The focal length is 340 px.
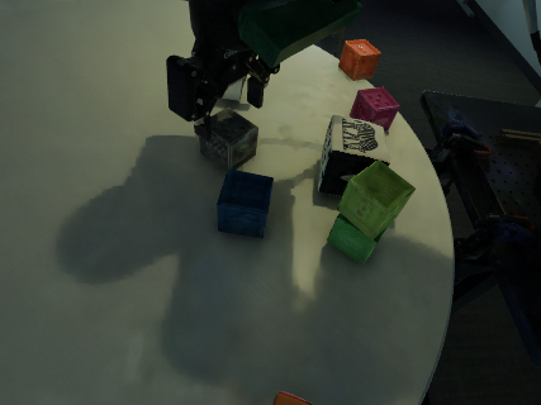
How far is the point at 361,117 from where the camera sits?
1.829ft

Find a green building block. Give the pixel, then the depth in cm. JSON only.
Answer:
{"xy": [346, 241], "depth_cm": 39.9}

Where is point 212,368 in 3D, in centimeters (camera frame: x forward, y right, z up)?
(32.9, -5.1, -15.5)

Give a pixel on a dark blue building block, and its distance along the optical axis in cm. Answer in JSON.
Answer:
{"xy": [248, 200], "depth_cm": 38.7}

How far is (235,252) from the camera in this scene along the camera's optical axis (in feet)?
1.323

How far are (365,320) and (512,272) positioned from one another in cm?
28.4

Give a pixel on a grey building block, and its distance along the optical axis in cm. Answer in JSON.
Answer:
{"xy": [227, 149], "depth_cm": 44.6}

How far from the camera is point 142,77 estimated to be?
578 millimetres

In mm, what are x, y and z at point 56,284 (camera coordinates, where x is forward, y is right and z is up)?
(367, -204, -79)

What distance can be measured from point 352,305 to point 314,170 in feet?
0.680

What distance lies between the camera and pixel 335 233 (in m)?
0.406

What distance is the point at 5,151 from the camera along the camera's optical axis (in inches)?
18.13

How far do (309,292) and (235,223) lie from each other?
11.7cm

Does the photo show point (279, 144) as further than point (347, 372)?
Yes

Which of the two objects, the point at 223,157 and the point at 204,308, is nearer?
the point at 204,308

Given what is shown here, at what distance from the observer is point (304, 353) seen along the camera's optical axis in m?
0.341

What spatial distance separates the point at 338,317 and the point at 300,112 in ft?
1.157

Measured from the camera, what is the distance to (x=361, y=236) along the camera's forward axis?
378 mm

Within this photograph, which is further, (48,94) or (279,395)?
(48,94)

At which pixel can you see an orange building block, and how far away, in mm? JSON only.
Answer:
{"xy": [355, 67], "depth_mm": 640}

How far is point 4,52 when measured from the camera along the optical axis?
0.574 metres

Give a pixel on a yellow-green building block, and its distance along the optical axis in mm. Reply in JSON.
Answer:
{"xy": [362, 200], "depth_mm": 345}
